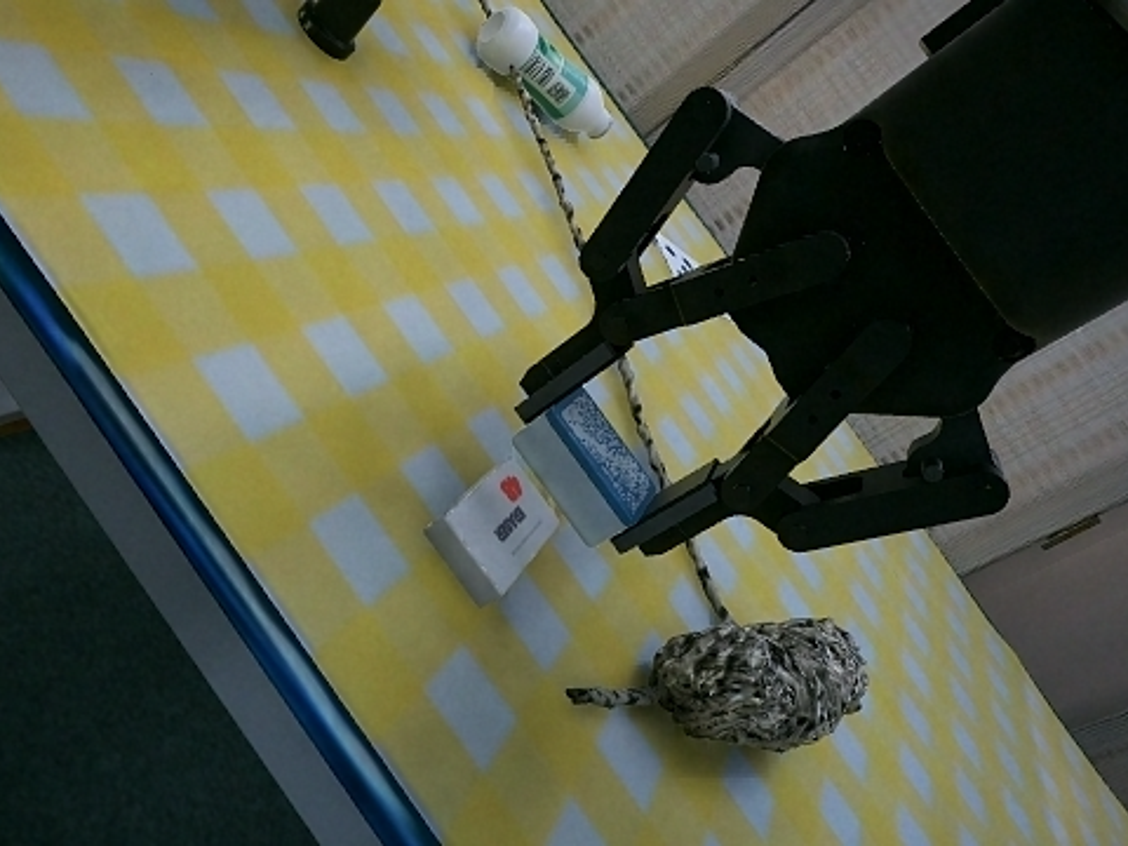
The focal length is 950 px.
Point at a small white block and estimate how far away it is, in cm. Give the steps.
Position in the image: (478, 532)
Edge pixels: (463, 494), (526, 568)
Apparent size = sqrt((526 - 463)^2 + (568 - 494)^2) = 97 px
Real size ≈ 3.2 cm
Distance = focal length * real size / apparent size = 950 * 3.2 / 97 = 31.3 cm
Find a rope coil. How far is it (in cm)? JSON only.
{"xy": [811, 680], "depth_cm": 35.2}
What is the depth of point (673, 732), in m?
0.348
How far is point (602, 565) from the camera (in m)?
0.378
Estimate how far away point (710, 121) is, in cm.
24.6
